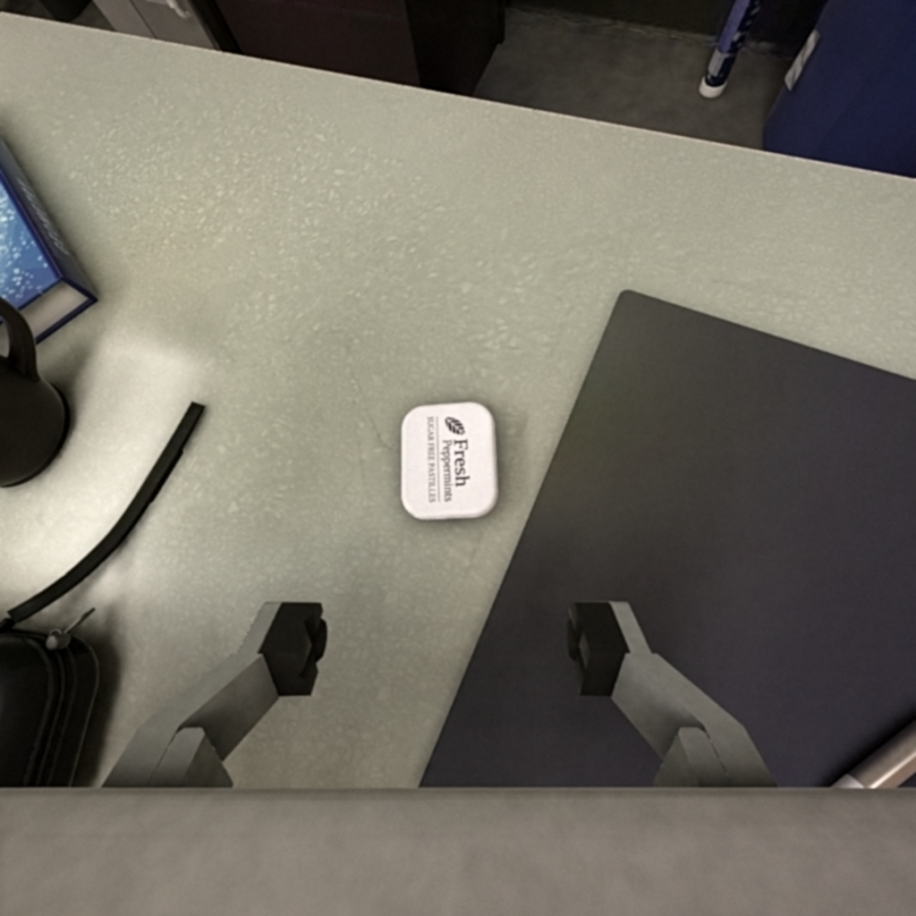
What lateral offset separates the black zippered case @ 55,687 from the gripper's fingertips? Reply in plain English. It's 179 mm to the left.
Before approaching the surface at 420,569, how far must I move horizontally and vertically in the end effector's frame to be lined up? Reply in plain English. Move 16 mm to the left and 60 mm down.
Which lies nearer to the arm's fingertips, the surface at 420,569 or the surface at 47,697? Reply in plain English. The surface at 420,569 is closer.
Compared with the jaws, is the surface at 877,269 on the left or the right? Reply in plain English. Right, as far as I can tell.
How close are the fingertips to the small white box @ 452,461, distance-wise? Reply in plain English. It's 101 mm.
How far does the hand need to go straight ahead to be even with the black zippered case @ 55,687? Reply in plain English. 30 mm or so.
